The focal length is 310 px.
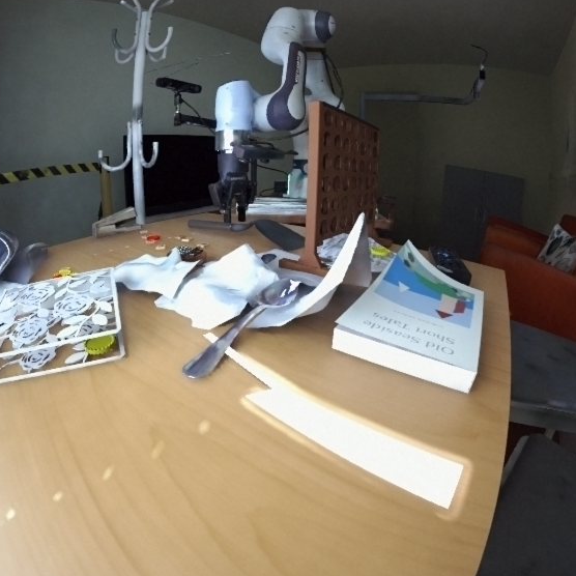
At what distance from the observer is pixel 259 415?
0.189 metres

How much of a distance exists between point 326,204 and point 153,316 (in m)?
0.286

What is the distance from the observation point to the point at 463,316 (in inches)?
10.95

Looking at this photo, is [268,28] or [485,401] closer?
[485,401]

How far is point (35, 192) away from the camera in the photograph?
1545mm

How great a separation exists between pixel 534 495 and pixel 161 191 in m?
2.518

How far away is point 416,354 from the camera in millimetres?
221

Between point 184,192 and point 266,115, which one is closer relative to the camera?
point 266,115

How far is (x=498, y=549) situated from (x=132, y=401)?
0.484 m

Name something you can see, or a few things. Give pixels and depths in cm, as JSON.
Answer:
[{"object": "coat stand", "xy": [141, 45], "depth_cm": 78.9}, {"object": "silver spoon", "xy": [269, 298], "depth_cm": 35.0}, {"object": "napkin holder", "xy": [75, 292], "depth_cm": 27.5}, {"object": "book", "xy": [389, 322], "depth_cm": 26.0}]

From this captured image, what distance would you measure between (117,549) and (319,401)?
15.9cm

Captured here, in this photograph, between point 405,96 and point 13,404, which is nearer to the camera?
point 13,404

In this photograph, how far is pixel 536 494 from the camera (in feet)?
0.961

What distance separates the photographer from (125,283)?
1.187 ft

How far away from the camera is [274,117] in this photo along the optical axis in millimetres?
613

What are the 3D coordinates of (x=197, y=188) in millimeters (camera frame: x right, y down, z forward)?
(-758, -839, 2395)

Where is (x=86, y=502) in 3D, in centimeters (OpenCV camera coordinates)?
(-10.6, 11.5, 10.9)

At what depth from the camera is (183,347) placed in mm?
259
